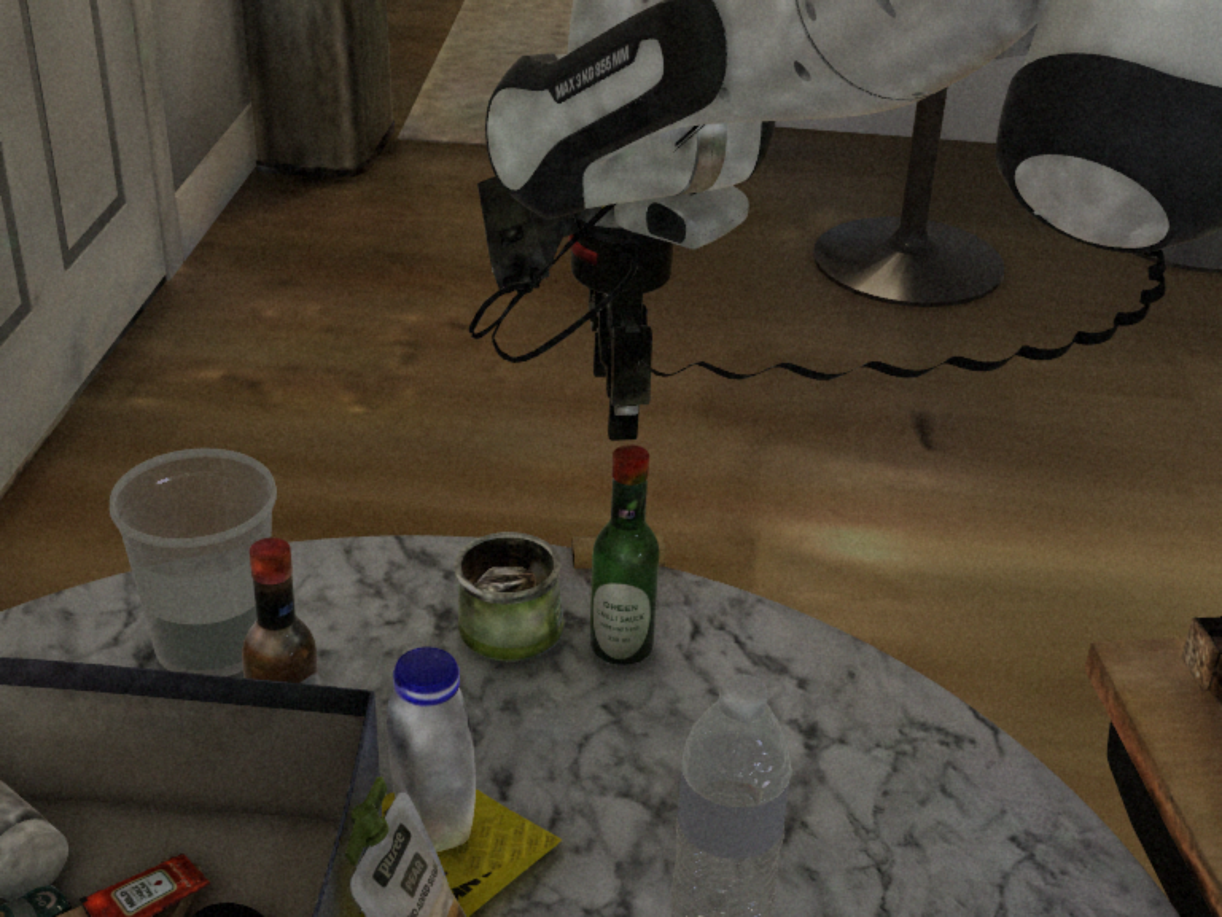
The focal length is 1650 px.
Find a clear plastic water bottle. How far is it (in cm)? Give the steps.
Pixel: (729, 854)
Edge pixels: (677, 806), (784, 816)
Apparent size = sqrt((784 - 677)**2 + (816 - 806)**2) = 107 px
Physical size ~ 6.2 cm
Distance = focal length * physical size / apparent size = 1650 * 6.2 / 107 = 95.6 cm
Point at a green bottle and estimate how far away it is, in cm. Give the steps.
Pixel: (610, 610)
Edge pixels: (592, 570), (658, 573)
Apparent size = sqrt((658 - 592)**2 + (573 - 570)**2) = 66 px
Physical size ~ 4.8 cm
Distance = focal length * physical size / apparent size = 1650 * 4.8 / 66 = 120.0 cm
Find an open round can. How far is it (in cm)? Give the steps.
Pixel: (498, 575)
Edge pixels: (505, 531), (512, 660)
Apparent size = sqrt((512 - 505)**2 + (660 - 531)**2) = 129 px
Physical size ~ 10.1 cm
Distance = focal length * physical size / apparent size = 1650 * 10.1 / 129 = 129.2 cm
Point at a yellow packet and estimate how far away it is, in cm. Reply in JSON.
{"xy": [463, 871], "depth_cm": 105.7}
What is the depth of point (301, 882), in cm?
104.5
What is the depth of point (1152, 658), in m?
1.186
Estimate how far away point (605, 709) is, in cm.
119.7
